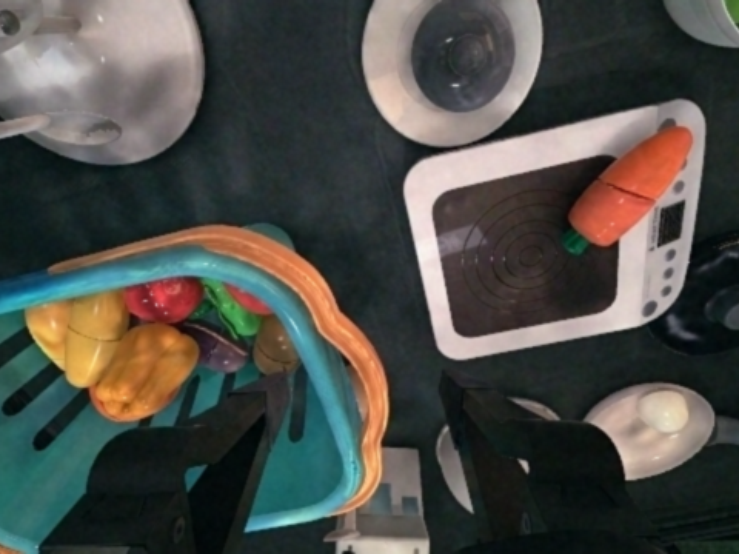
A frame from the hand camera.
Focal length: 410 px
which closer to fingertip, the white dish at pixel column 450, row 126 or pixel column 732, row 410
the white dish at pixel column 450, row 126
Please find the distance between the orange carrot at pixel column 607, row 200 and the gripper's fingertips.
about 0.162 metres
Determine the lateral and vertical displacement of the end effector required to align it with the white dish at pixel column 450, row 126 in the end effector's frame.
0.049 metres right, 0.113 metres up
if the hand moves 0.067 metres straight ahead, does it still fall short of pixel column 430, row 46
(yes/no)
yes
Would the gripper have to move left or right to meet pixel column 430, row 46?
right
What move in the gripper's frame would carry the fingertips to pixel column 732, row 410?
0.334 metres right, 0.128 metres down, 0.194 metres forward
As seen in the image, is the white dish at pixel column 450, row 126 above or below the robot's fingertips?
above
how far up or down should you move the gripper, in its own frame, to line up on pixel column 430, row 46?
0.152 metres up
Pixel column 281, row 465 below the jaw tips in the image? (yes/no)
yes
